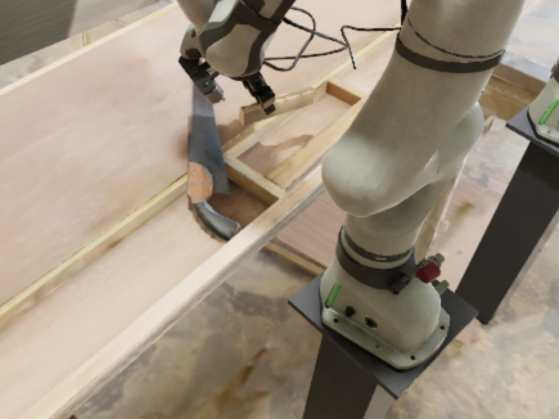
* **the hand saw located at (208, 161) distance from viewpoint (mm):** 1223
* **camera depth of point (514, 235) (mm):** 1624
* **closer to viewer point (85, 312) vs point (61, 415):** point (61, 415)
